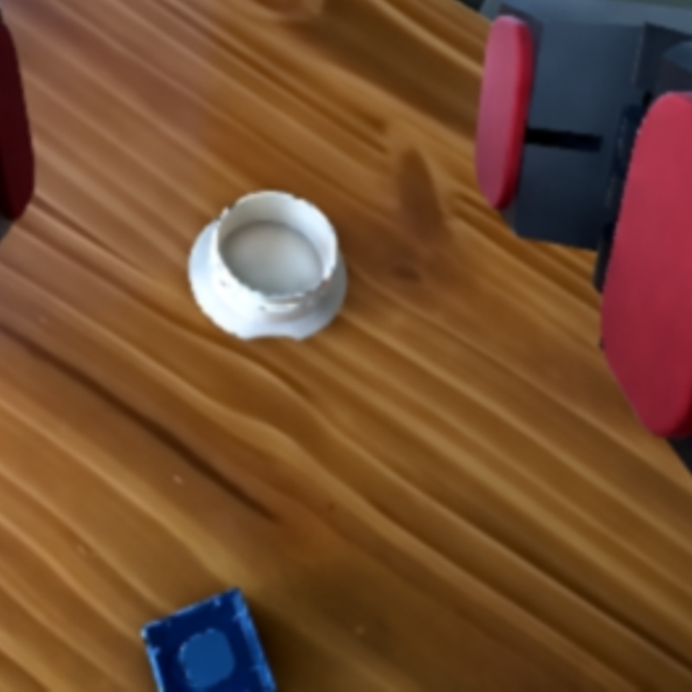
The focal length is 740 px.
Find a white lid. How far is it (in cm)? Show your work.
Position in the image: (266, 252)
Opposite edges: (189, 266), (346, 266)
Size in pixels = 346 - 189 = 157 px
Actual size ≈ 6.8 cm
Depth = focal length × actual size / size in pixels = 740 × 6.8 / 157 = 32.1 cm
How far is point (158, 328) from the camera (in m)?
0.30
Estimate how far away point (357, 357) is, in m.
0.30
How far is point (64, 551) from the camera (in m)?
0.25
